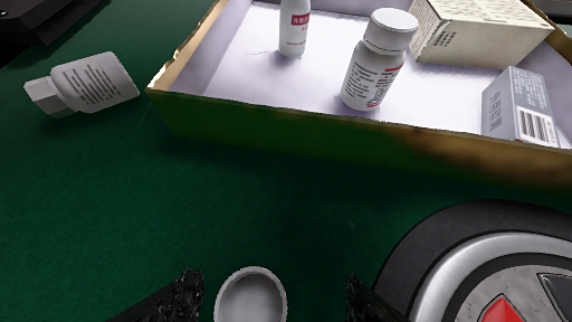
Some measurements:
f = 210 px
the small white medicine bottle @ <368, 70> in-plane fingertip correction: right: 6cm / up: 10cm
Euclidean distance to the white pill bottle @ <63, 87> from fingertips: 18cm
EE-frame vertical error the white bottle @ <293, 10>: up: 15cm
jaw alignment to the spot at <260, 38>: left: 2cm / up: 15cm
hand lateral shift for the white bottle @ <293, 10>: right: 1cm
